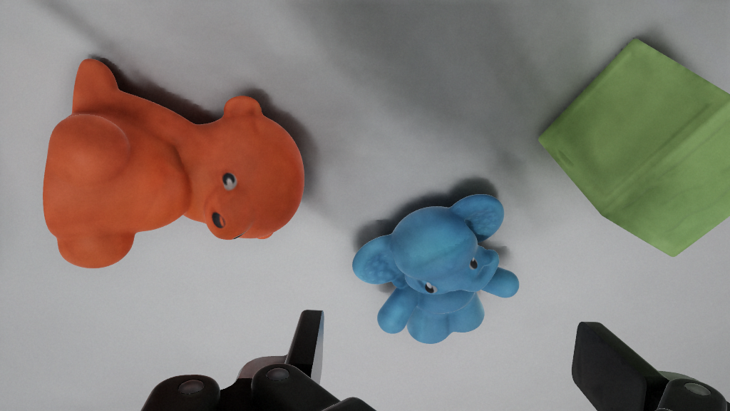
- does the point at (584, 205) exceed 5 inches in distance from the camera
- yes
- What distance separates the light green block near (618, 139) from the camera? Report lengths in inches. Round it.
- 7 inches
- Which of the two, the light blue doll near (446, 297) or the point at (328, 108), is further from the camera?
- the light blue doll near (446, 297)
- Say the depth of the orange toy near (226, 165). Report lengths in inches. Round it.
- 6 inches
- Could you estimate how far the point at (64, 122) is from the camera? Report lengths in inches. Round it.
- 5 inches
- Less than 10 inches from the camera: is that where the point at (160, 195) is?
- yes
